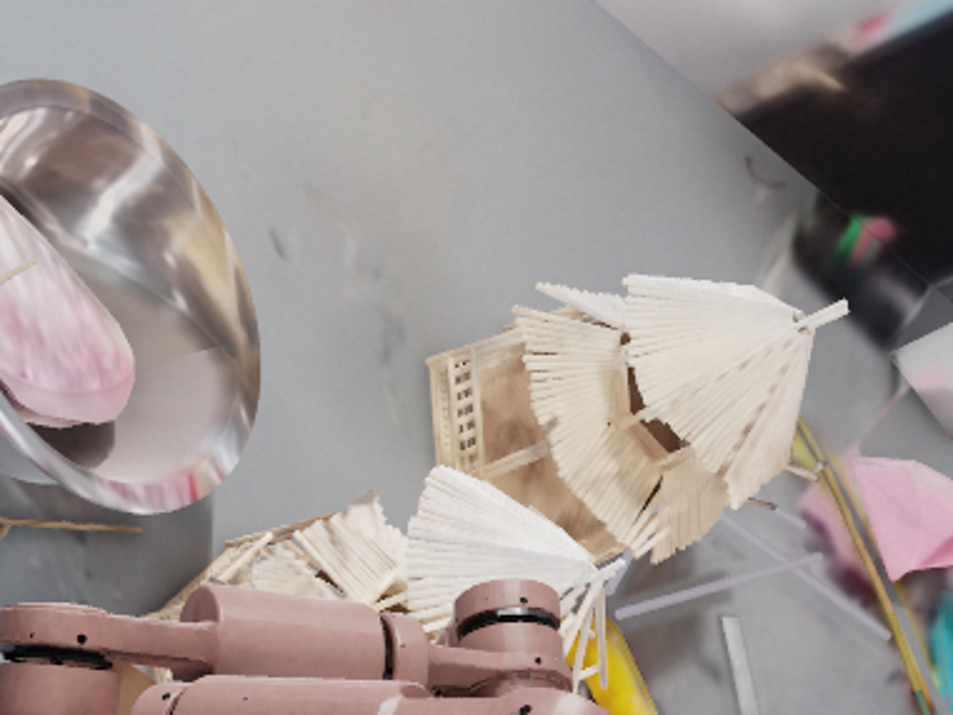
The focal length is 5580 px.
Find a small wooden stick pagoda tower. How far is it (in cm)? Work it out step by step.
Location: (681, 371)
Edges: (432, 427), (800, 412)
Span in pixels = √((800 − 432)² + (427 − 412)²) = 368 px
True span ≈ 24.2 cm
Distance = focal length × true span ÷ span in pixels = 5580 × 24.2 ÷ 368 = 366.9 cm
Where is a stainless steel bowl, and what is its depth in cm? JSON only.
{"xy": [133, 211], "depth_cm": 340.1}
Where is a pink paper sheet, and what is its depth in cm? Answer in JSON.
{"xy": [889, 488], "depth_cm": 393.1}
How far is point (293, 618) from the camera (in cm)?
284.6
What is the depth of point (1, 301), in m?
3.30
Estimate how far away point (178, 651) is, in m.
2.82
